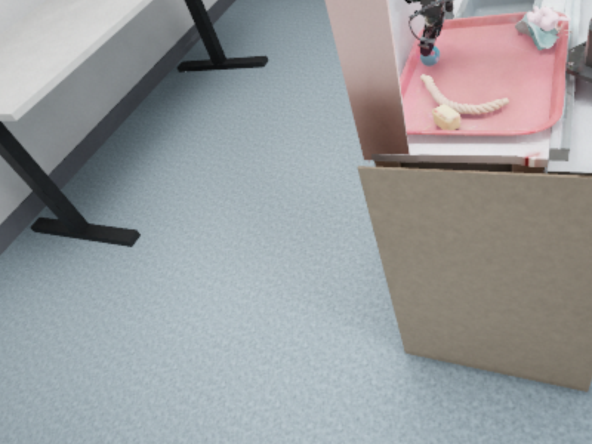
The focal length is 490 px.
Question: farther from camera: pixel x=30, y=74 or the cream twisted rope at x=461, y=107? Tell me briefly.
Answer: That's pixel x=30, y=74.

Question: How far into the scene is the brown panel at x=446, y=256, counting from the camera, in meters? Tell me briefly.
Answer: Depth: 1.01 m.

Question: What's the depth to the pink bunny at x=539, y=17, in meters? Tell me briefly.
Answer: About 0.98 m.

